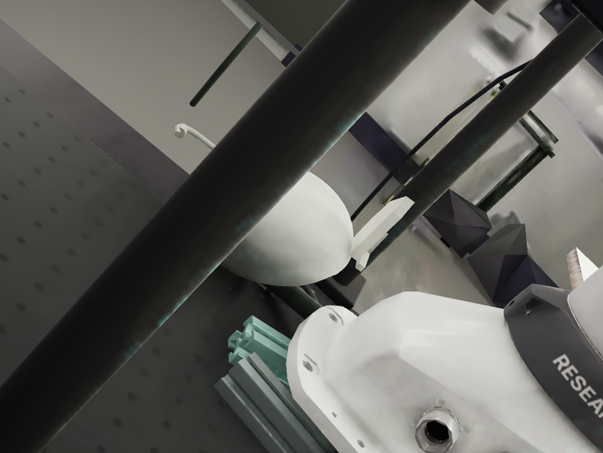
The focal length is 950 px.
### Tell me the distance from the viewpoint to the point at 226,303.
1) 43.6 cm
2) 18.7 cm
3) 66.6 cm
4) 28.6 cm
3

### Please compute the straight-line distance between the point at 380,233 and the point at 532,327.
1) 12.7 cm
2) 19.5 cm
1

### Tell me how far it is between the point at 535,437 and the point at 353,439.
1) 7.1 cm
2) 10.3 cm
2

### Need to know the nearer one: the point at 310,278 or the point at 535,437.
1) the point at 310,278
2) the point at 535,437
2

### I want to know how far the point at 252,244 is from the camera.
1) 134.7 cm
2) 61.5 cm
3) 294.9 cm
2

